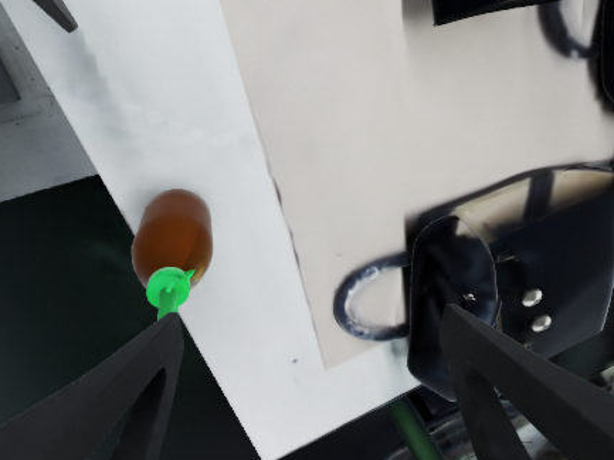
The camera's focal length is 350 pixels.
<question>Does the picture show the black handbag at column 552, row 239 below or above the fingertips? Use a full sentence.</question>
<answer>The black handbag at column 552, row 239 appears above the fingertips in the picture.</answer>
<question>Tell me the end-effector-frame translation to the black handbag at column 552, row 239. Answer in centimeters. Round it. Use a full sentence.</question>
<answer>The hand-frame displacement from the fingertips to the black handbag at column 552, row 239 is 28 cm right, 13 cm down and 26 cm forward.</answer>
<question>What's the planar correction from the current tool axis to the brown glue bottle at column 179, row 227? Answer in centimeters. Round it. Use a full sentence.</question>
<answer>To line the gripper up with the brown glue bottle at column 179, row 227 in its own frame, it should move 9 cm left and 5 cm down.</answer>
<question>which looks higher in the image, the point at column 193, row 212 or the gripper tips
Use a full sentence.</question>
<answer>The point at column 193, row 212 is higher in the image.</answer>
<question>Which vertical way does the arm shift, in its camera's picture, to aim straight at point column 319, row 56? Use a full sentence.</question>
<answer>In the wrist camera frame, the gripper points at point column 319, row 56 by going up.</answer>
